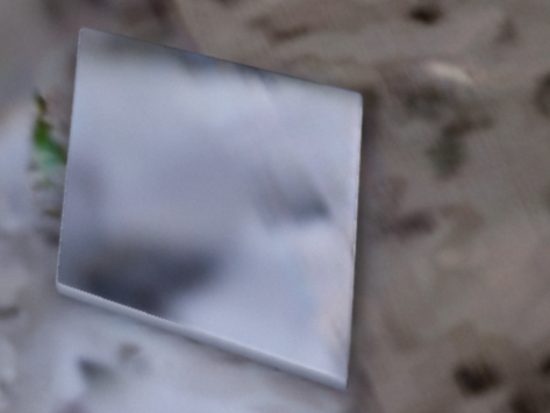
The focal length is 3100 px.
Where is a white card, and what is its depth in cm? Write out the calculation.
Location: (243, 241)
Edge pixels: (66, 172), (355, 242)
Size in the image = √((355 - 66)² + (242 - 172)²) = 297 px
Physical size ≈ 5.0 cm
Depth = focal length · physical size / size in the image = 3100 · 5.0 / 297 = 52.2 cm
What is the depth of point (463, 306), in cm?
50.9
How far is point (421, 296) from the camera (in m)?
0.510
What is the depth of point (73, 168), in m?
0.519
